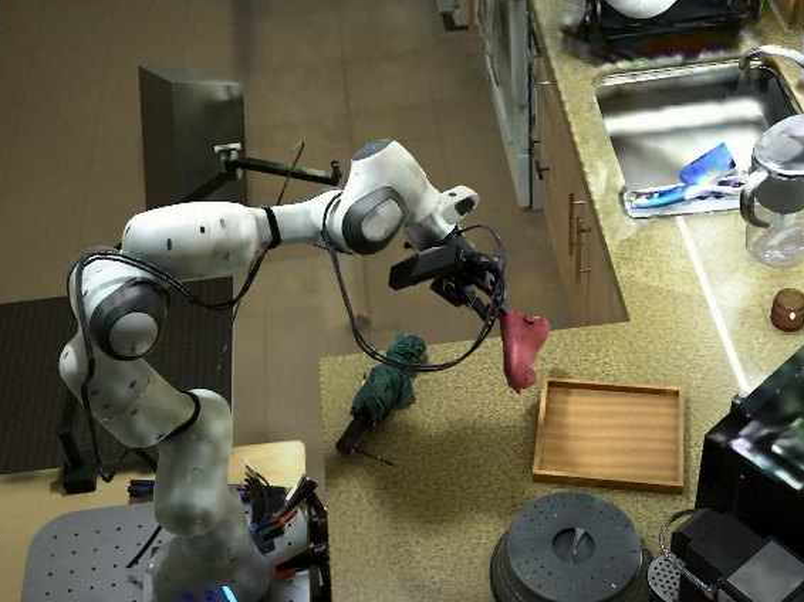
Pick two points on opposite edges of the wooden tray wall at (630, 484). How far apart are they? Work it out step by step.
Physical span ≈ 24.2 cm
Endpoints: (537, 476), (682, 489)
Span in the image = √((682 - 537)² + (489 - 476)²) = 146 px
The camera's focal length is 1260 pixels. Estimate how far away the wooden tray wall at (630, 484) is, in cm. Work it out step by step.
Depth = focal length × physical span / span in the image = 1260 × 24.2 / 146 = 208.8 cm
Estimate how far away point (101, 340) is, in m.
1.713
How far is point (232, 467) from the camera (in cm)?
244.0
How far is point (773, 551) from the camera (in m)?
1.758
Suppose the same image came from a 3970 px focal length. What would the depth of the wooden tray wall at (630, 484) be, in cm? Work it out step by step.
Depth = focal length × physical span / span in the image = 3970 × 24.2 / 146 = 658.0 cm
